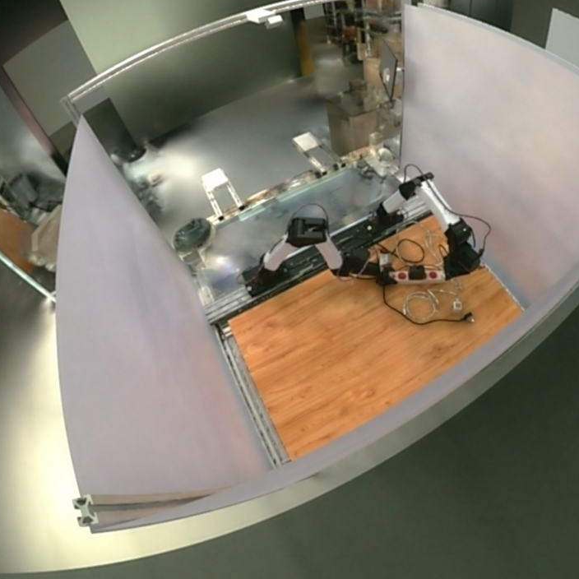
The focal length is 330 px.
I'd like the distance from the camera to the surface at (x=195, y=260). Answer in m.

Around 1.51 m.

Which is nearer in depth, the surface at (x=432, y=371) or the surface at (x=196, y=256)?

The surface at (x=432, y=371).

I want the depth gap: how far behind the surface at (x=470, y=539) is the surface at (x=533, y=375), in m?

Around 0.38 m.

In this picture, how far from the camera is the surface at (x=241, y=561), in m?

Around 1.44 m.

Depth estimate for the surface at (x=332, y=501), please. Answer in m.

Around 1.56 m.

Please compute the straight-line distance between the surface at (x=432, y=371) and the surface at (x=332, y=501). Answer in m.

Around 1.03 m.

